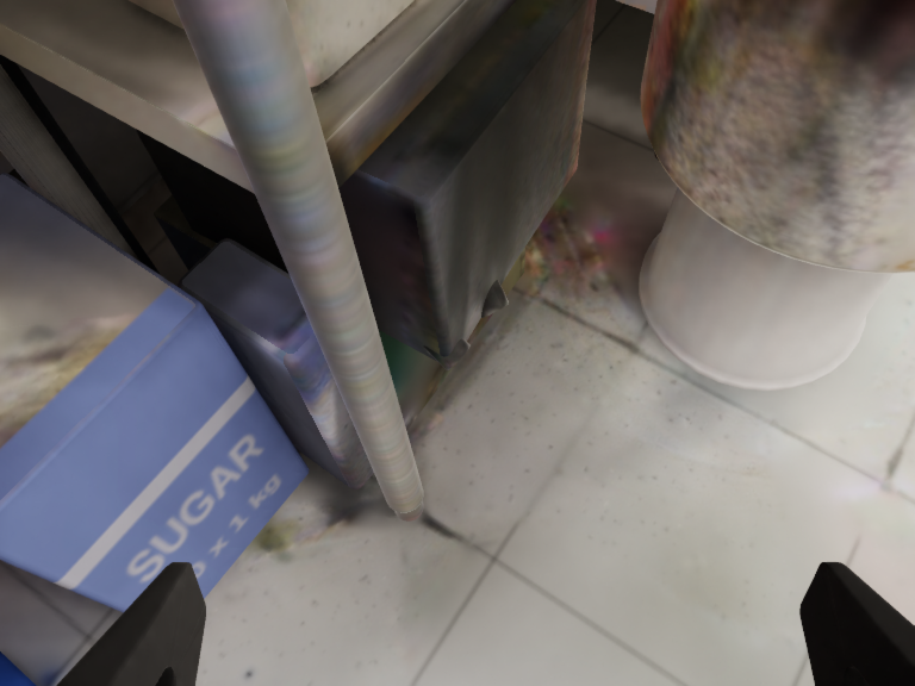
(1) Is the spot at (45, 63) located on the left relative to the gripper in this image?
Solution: yes
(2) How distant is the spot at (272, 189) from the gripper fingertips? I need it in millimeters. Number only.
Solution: 273
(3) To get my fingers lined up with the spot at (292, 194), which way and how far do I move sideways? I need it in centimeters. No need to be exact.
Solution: left by 8
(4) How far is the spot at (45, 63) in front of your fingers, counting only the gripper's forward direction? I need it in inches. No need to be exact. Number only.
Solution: 15
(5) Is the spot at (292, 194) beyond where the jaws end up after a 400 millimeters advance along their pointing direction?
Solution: no
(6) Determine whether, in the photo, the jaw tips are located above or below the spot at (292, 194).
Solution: below
